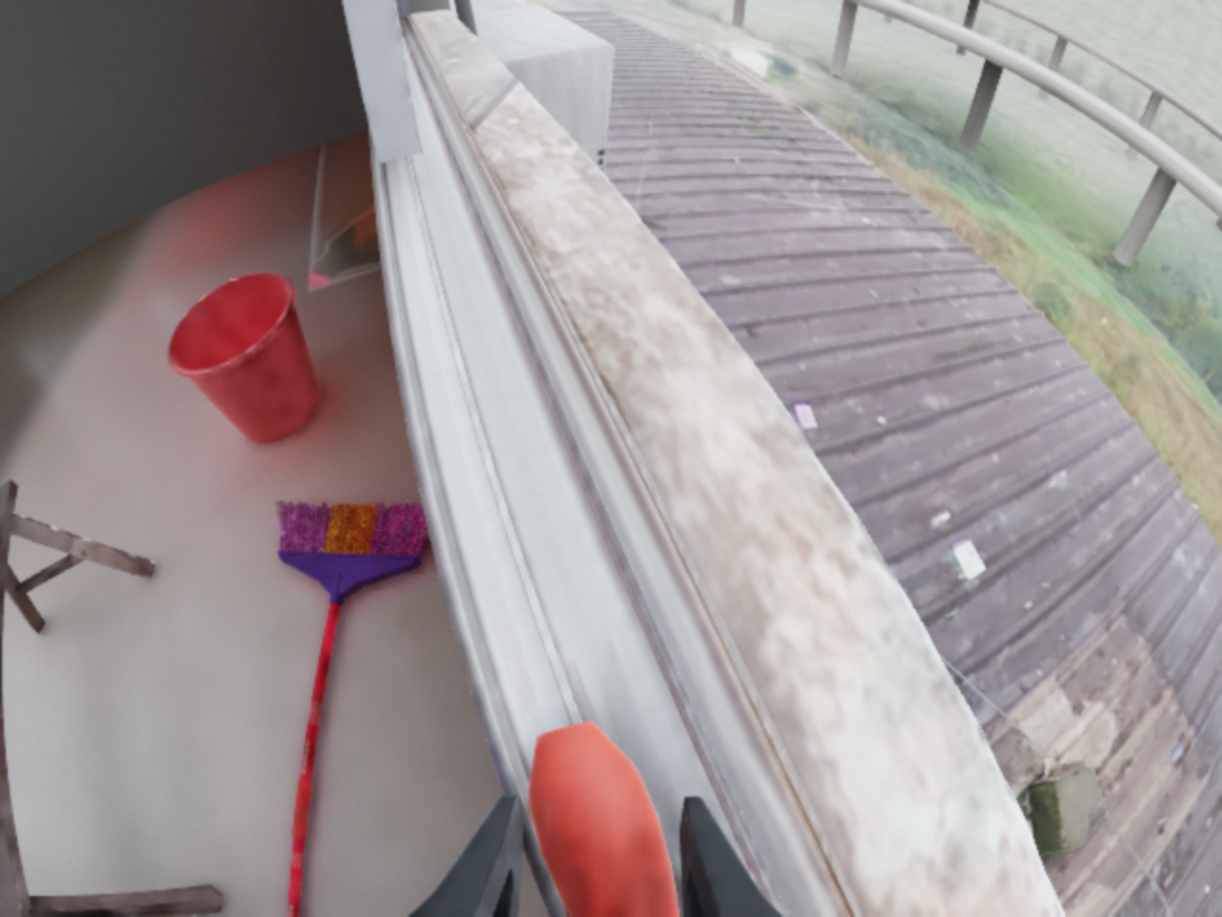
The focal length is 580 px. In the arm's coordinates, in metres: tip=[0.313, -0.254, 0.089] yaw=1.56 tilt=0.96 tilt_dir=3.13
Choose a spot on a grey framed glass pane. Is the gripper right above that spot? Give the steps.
Grey framed glass pane: at (384, 85)
Going straight down, the gripper lands at: (601, 814)
Gap right in the picture ≈ -0.138 m
Gap up in the picture ≈ 0.352 m
Picture right, in the arm's axes = (cos(yaw), sin(yaw)) = (cos(1.56), sin(1.56)) = (0.011, 1.000)
Picture up, in the arm's axes = (-sin(yaw), cos(yaw)) = (-1.000, 0.011)
Move = gap right × picture right + gap up × picture up = -0.138 × (0.011, 1.000) + 0.352 × (-1.000, 0.011) = (-0.354, -0.134) m
Target = tip + move = (0.313, -0.254) + (-0.354, -0.134) = (-0.041, -0.388) m
Distance to move = √((-0.354)² + (-0.134)²) = 0.379 m
Lined up (within 0.02 m)? 0.379 ≥ 0.02, so no
